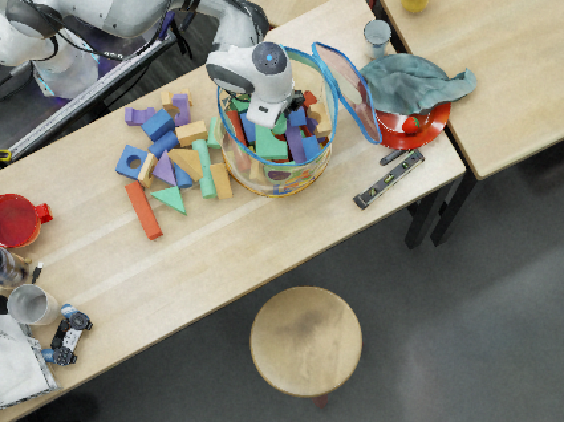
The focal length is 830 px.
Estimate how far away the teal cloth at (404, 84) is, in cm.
222.6
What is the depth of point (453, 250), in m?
3.210
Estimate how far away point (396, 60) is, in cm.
222.6
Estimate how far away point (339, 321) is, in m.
2.488
